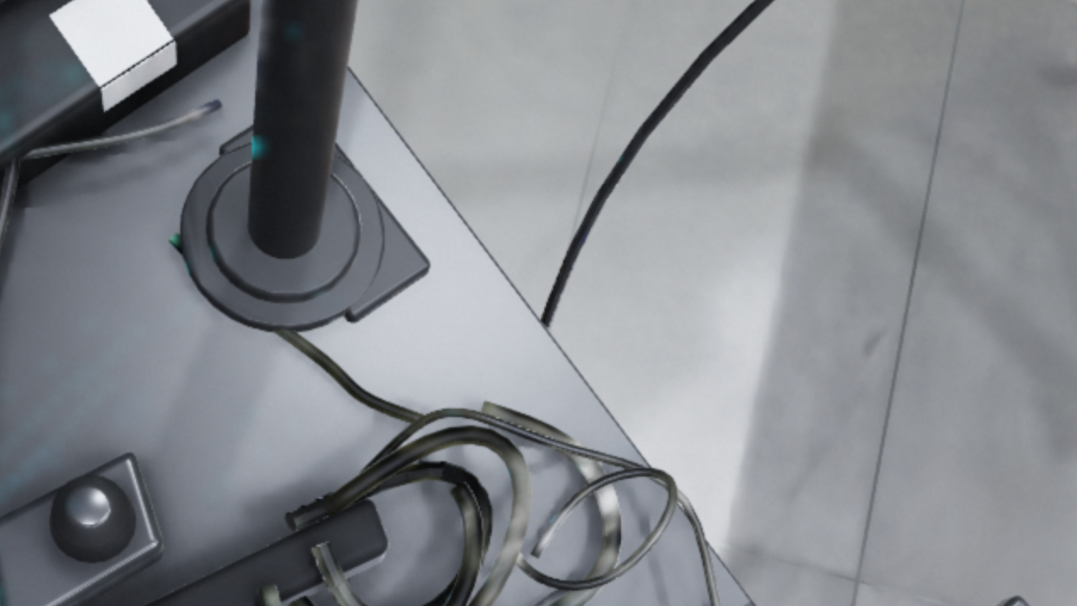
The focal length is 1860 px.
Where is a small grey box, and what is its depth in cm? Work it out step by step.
Pixel: (77, 560)
Endpoints: (44, 493), (98, 596)
Size in the image = √((98 − 44)² + (596 − 493)²) = 116 px
Actual size ≈ 3.8 cm
Depth = focal length × actual size / size in the image = 1860 × 3.8 / 116 = 60.9 cm
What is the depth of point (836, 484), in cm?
157.9
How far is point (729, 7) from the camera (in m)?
1.685
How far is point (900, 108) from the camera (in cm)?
168.9
